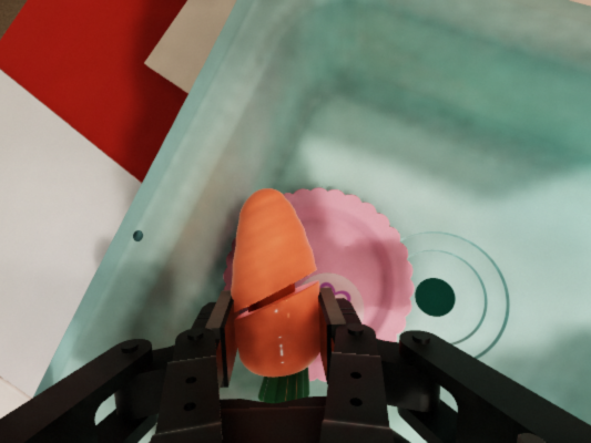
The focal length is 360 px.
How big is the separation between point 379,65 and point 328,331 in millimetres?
119

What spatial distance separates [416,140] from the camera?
180mm

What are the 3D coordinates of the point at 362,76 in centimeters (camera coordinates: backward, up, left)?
(-17.8, 7.1, -3.2)

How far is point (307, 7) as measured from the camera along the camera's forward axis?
0.134m

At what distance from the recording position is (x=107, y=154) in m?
0.267

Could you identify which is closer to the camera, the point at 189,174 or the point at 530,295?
the point at 189,174

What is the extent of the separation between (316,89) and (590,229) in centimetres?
14.0

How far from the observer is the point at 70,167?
0.878 ft

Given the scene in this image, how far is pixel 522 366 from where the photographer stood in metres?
0.162

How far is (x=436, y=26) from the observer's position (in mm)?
128

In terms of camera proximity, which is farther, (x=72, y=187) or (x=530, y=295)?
(x=72, y=187)

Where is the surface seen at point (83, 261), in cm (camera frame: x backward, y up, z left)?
(-25.6, -3.0, 15.6)

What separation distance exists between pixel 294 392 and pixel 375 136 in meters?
0.125

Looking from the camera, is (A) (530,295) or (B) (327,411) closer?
(B) (327,411)

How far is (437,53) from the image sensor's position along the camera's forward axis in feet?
0.459

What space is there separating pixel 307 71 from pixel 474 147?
87 mm

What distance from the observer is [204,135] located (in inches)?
5.18
